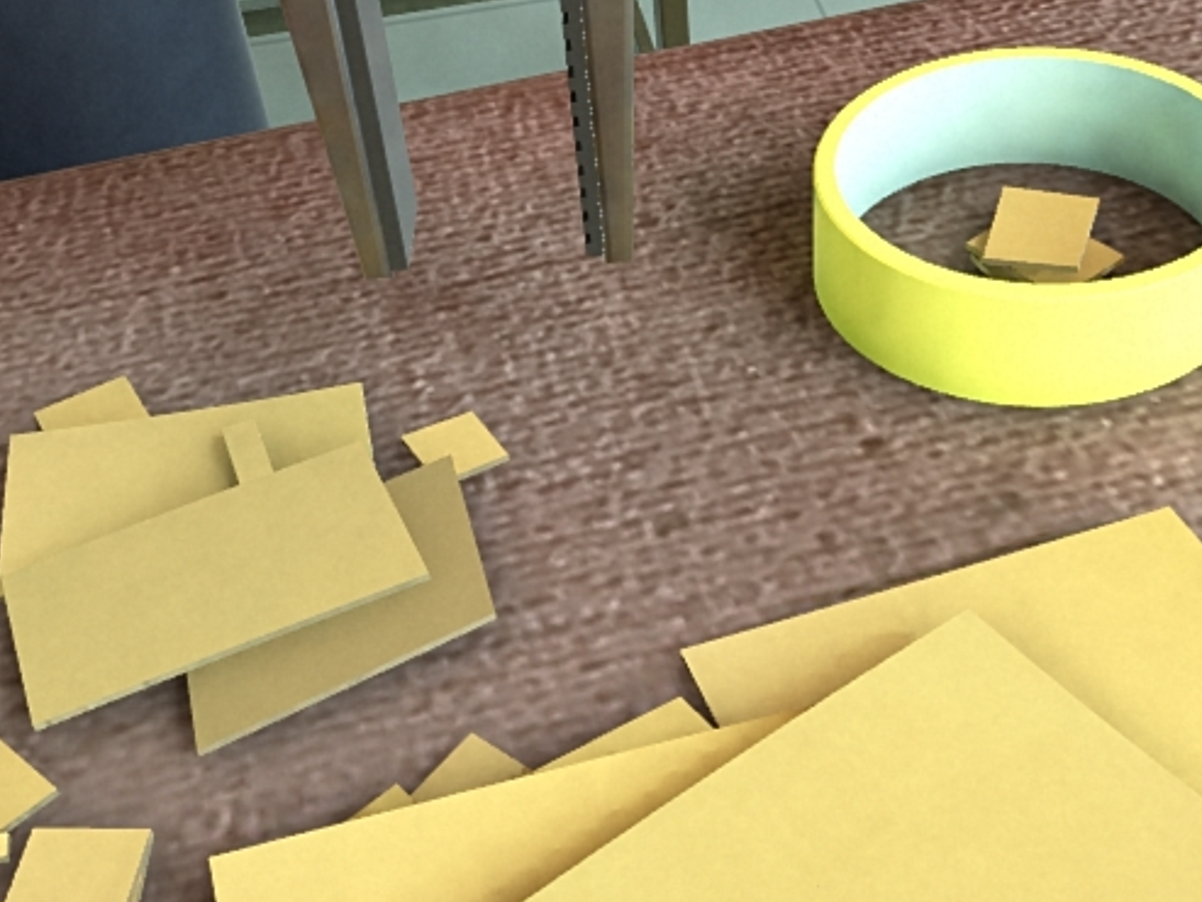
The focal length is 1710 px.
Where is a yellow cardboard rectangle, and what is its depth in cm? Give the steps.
Pixel: (342, 522)
Edges: (12, 624), (382, 481)
Apparent size = sqrt((382 - 12)**2 + (624 - 481)**2) = 397 px
Actual size ~ 6.6 cm
Depth = focal length * actual size / apparent size = 1710 * 6.6 / 397 = 28.4 cm
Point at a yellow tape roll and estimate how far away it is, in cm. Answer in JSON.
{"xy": [896, 135], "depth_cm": 34.6}
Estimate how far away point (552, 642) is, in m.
0.279
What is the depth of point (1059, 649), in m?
0.267
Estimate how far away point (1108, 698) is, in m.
0.260
